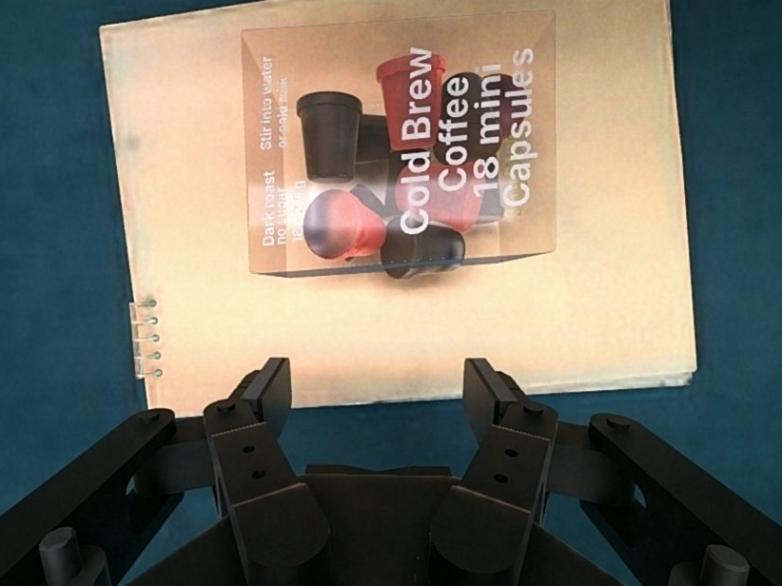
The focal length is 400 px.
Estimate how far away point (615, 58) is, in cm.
20.5
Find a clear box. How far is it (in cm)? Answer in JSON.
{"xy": [350, 159], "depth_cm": 14.6}
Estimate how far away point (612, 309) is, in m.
0.21
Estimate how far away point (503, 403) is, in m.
0.11
